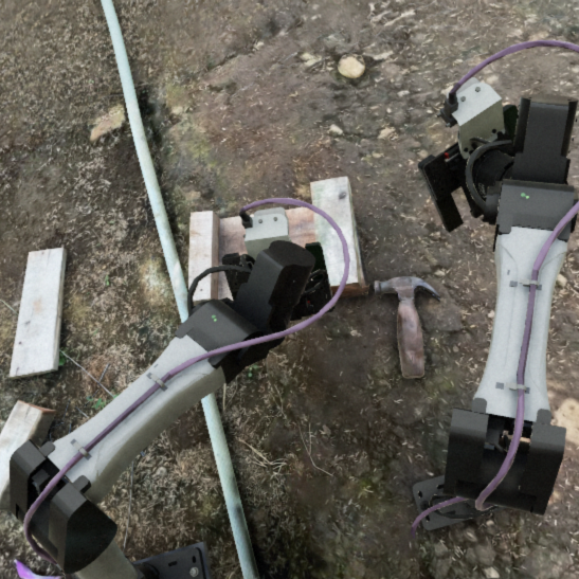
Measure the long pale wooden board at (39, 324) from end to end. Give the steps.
True size ≈ 26.1 cm
Endpoints: (32, 375), (52, 248)
Size in the image = √((52 - 32)² + (375 - 248)²) = 129 px
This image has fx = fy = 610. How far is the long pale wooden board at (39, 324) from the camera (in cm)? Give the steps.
Distance from the camera = focal length · true size / size in the image = 610 · 26.1 / 129 = 123.4 cm
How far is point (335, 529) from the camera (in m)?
0.93
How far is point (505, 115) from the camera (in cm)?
72.8
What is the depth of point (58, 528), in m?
0.57
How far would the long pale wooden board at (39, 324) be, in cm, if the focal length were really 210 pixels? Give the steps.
Distance from the camera = focal length · true size / size in the image = 210 · 26.1 / 129 = 42.5 cm
